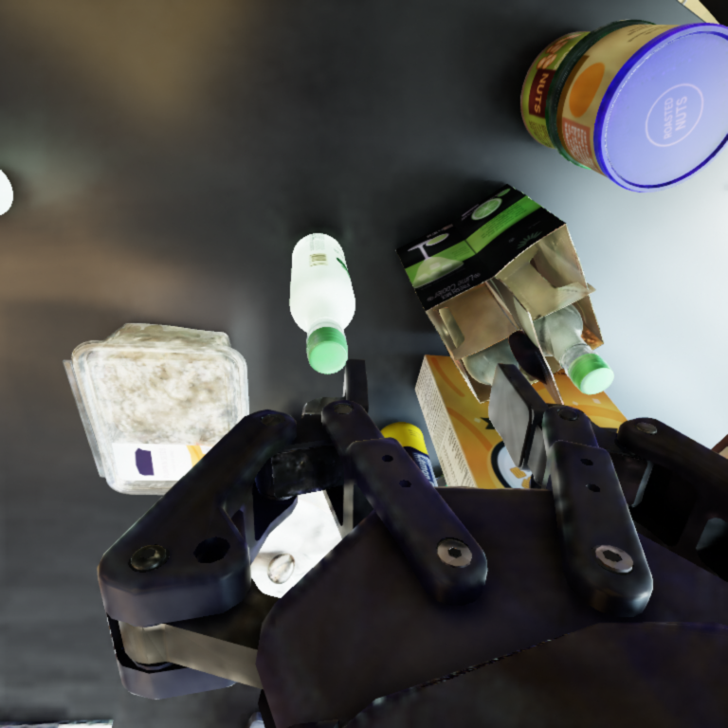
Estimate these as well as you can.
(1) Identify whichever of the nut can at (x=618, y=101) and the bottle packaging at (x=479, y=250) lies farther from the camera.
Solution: the bottle packaging
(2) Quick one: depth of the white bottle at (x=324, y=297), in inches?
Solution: roughly 12.7 in
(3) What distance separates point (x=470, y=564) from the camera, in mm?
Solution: roughly 72 mm
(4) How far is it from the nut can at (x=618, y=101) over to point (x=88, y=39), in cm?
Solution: roughly 34.4 cm
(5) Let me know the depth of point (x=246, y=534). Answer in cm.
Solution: roughly 10.4 cm
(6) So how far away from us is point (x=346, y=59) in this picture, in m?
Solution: roughly 0.340 m
